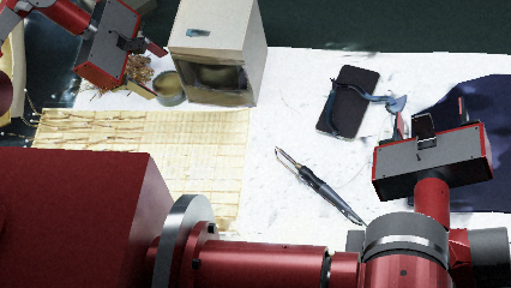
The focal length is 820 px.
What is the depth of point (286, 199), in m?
1.427
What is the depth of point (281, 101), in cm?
155.1
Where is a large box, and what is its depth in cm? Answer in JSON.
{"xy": [236, 18], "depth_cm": 144.8}
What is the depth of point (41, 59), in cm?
165.7
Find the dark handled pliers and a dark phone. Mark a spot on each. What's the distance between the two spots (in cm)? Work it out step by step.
Dark handled pliers: at (329, 113), depth: about 150.2 cm
Dark phone: at (343, 106), depth: about 151.9 cm
Offset across the image: about 3.0 cm
Depth offset = 151.9 - 150.2 = 1.7 cm
Distance = sqrt(offset across the image^2 + depth offset^2) = sqrt(3.0^2 + 1.7^2) = 3.4 cm
